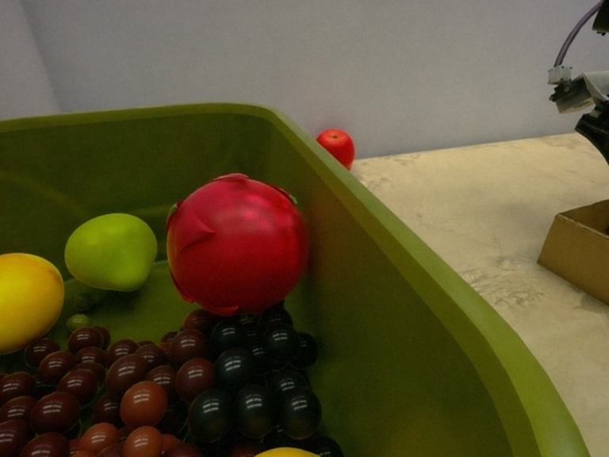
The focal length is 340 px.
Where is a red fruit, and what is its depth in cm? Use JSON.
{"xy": [238, 248], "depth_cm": 16.8}
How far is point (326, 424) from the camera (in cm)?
21.2
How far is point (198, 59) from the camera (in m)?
0.51
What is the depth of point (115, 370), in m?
0.18
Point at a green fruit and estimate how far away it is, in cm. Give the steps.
Pixel: (107, 248)
Edges: (106, 289), (115, 213)
Apparent size = √((115 - 106)² + (289 - 213)²) = 77 px
Real size ≈ 6.5 cm
Distance from the camera = focal length × real size / apparent size = 340 × 6.5 / 77 = 28.7 cm
